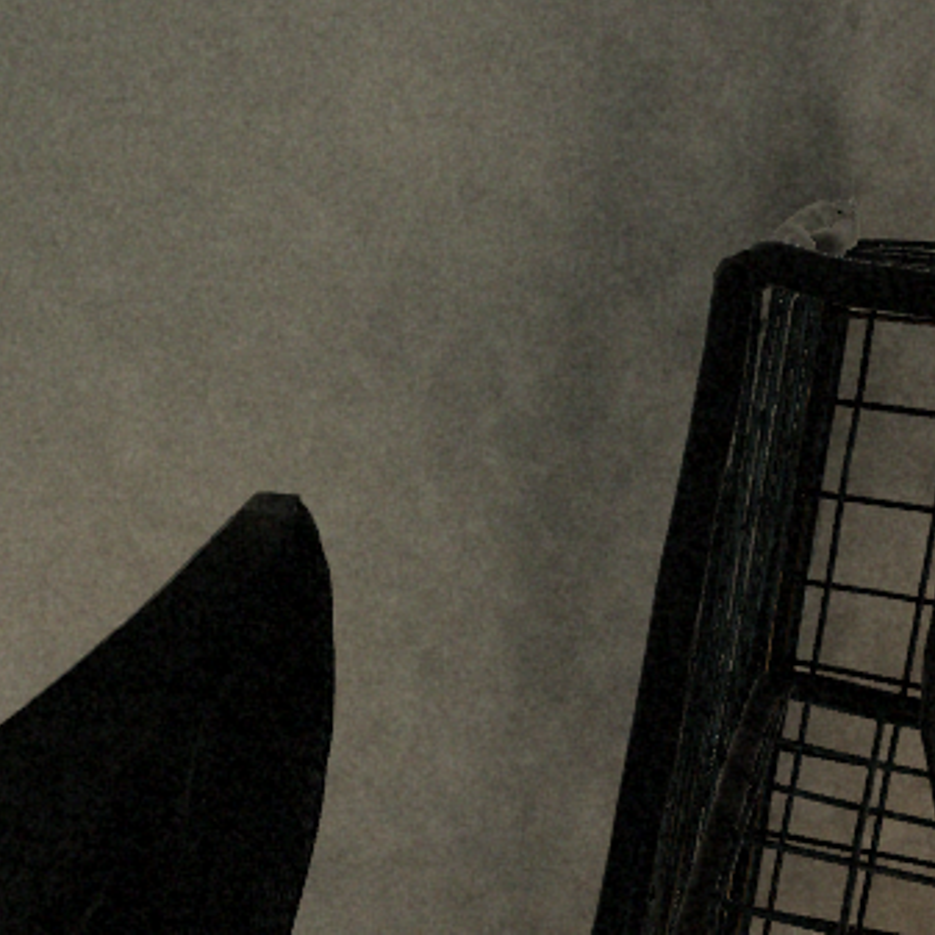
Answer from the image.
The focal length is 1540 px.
Operator: Is the black wire rack at (805, 270) leftwards compared to the claw?
A) Yes B) No
Robot: B
Operator: Verify: TCP axis passes within 30 millimetres of point (620, 431).
A) Yes B) No
Robot: B
Operator: To aim at the black wire rack at (805, 270), must I shift up or down in what my camera sees?
A) down B) up
Robot: B
Operator: Ignoring left-right and up-down, how far ahead of the fingers along the approach axis is the black wire rack at (805, 270)?
Robot: 16 millimetres
Operator: How far should the end effector advance along its axis to be level with point (620, 431)?
A) 230 millimetres B) 126 millimetres
Robot: B
